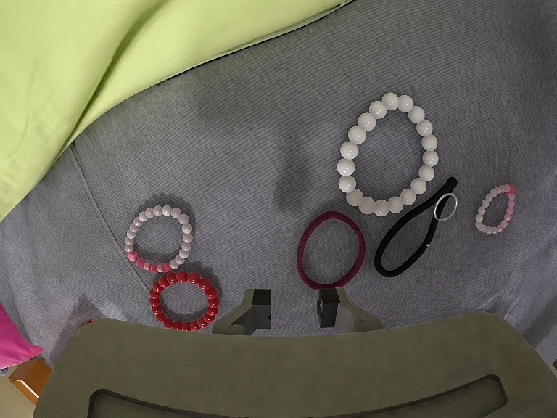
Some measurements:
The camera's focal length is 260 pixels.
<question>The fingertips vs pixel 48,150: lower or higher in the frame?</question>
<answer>Lower.</answer>
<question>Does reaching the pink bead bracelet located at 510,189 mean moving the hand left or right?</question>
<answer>Right.</answer>
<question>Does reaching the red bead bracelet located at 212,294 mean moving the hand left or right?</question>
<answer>Left.</answer>
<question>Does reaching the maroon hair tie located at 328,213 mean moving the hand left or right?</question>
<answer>Right.</answer>
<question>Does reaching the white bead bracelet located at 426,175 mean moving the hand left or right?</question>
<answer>Right.</answer>
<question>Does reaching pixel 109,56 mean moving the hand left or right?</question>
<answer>Left.</answer>
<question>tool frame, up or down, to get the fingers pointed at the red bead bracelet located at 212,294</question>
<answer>Down.</answer>
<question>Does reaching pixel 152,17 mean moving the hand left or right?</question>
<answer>Left.</answer>
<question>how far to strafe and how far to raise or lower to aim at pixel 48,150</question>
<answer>Left 0.175m, up 0.095m.</answer>
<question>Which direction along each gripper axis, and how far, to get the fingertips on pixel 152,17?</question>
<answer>Left 0.080m, up 0.165m, forward 0.008m.</answer>
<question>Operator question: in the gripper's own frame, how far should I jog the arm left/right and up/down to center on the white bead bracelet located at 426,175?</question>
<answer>Right 0.087m, up 0.070m.</answer>
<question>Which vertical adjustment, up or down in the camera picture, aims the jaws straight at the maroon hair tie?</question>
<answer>Up.</answer>
